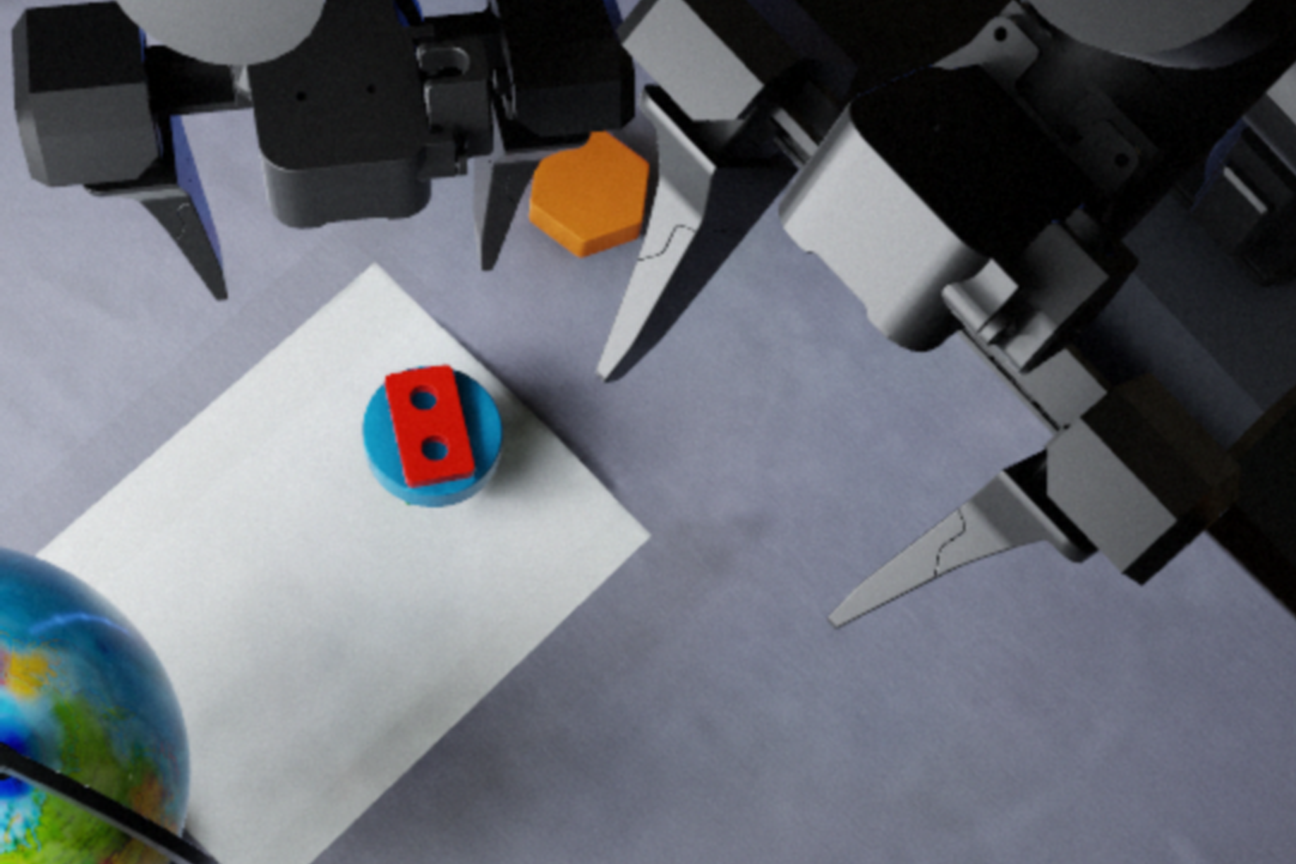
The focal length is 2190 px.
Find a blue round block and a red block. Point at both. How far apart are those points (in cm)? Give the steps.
Blue round block: at (473, 400), depth ≈ 81.6 cm
Red block: at (422, 432), depth ≈ 80.3 cm
Gap across the image ≈ 2.2 cm
Depth gap = 81.6 - 80.3 = 1.3 cm
Distance = √(gap across the image² + depth gap²) = √(2.2² + 1.3²) = 2.6 cm
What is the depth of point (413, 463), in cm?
80.0
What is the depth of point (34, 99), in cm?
64.6
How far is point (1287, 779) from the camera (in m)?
0.87
